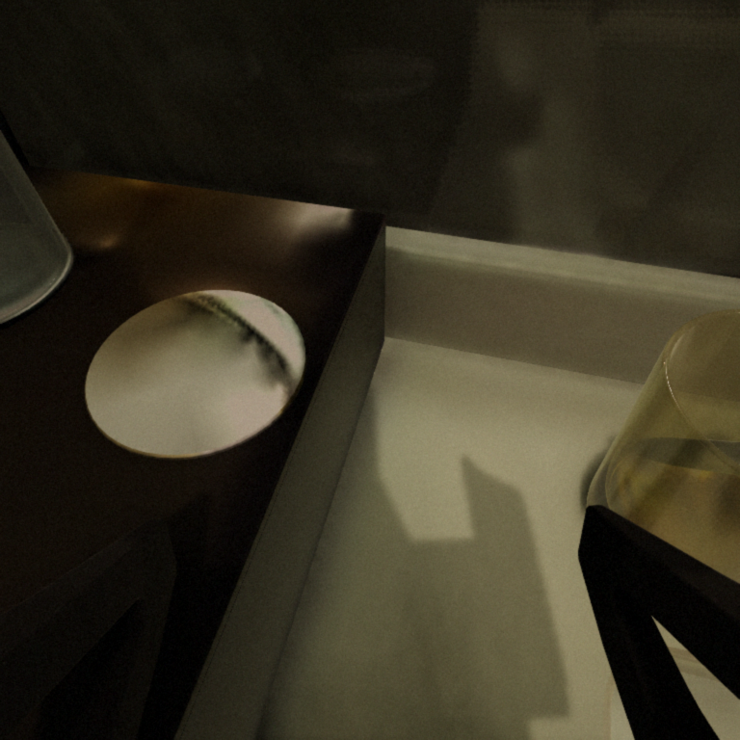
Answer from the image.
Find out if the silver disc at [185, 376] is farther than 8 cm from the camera Yes
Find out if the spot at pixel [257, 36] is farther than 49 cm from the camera No
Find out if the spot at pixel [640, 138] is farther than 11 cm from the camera Yes
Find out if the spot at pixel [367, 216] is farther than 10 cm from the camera Yes
